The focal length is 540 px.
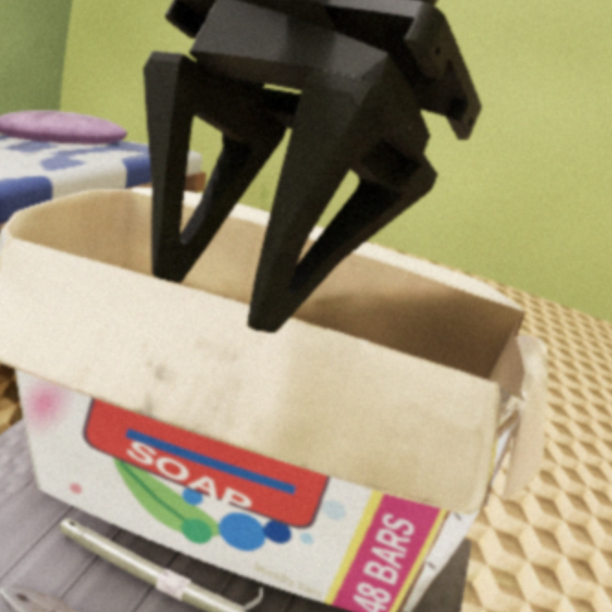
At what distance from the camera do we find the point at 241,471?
31.1 centimetres

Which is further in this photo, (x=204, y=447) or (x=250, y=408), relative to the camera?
(x=204, y=447)

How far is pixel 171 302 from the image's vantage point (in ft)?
0.869

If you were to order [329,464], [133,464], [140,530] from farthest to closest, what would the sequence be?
[140,530], [133,464], [329,464]

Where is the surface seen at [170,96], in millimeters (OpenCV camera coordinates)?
(-44, -69, 164)

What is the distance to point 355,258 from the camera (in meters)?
0.368

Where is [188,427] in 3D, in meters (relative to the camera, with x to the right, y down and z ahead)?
(-0.055, 0.055, 0.242)

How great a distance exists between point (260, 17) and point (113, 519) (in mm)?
361

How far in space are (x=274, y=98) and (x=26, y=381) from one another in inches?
10.17

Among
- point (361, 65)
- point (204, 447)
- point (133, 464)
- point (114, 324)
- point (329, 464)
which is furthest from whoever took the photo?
point (133, 464)

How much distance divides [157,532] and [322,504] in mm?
141

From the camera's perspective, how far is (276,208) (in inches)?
5.88

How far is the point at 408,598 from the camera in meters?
0.324

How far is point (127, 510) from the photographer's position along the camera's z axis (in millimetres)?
362

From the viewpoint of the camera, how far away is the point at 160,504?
347 mm

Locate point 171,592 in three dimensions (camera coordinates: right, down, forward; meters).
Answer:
(-0.092, 0.191, 0.321)

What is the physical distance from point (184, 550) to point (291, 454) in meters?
0.194

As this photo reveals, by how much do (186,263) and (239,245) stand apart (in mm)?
201

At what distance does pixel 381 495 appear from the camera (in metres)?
0.295

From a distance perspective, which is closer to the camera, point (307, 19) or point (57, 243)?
point (307, 19)

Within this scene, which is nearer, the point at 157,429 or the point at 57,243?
the point at 157,429

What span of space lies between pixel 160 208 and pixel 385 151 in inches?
2.99

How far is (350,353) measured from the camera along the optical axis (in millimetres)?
254
